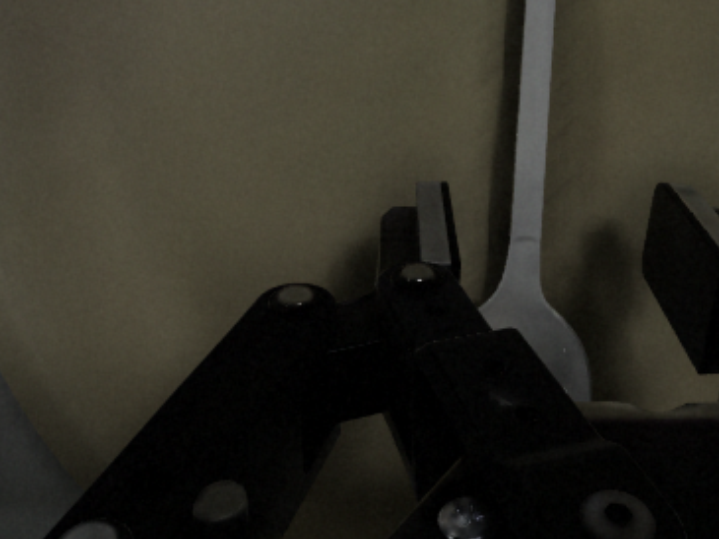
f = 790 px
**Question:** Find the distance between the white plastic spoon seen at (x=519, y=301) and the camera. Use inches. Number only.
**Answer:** 7.0

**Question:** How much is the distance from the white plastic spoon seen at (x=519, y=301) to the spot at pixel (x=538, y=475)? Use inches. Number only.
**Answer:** 4.2

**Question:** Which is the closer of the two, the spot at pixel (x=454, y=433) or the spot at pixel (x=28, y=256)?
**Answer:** spot at pixel (x=454, y=433)

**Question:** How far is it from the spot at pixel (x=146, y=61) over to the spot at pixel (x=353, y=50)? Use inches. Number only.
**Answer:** 1.7

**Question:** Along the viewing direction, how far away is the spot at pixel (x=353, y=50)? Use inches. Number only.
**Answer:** 6.7

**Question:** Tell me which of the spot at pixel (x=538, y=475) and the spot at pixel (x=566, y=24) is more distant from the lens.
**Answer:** spot at pixel (x=566, y=24)

